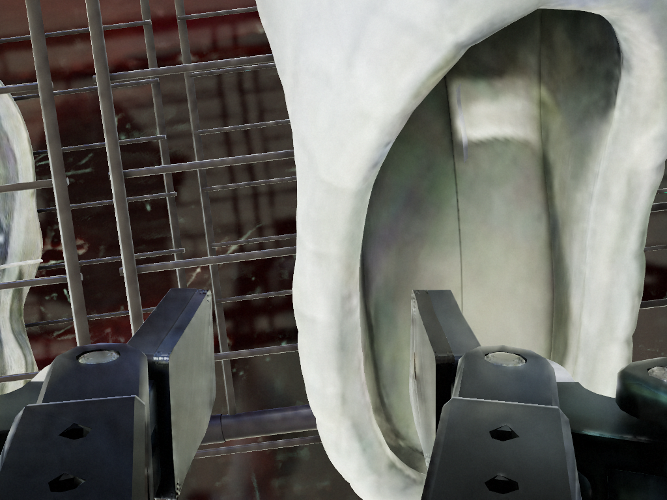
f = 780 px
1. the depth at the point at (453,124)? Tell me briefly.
Depth: 21.2 centimetres.
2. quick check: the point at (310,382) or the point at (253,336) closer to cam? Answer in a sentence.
The point at (310,382) sits closer.
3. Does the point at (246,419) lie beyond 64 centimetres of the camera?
no
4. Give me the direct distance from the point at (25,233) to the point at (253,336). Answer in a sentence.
It's about 20.8 centimetres.
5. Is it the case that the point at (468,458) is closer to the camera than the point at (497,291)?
yes
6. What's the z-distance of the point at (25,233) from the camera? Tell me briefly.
Maybe 38.7 centimetres.
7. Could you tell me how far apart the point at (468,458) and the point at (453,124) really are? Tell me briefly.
Looks like 15.9 centimetres.
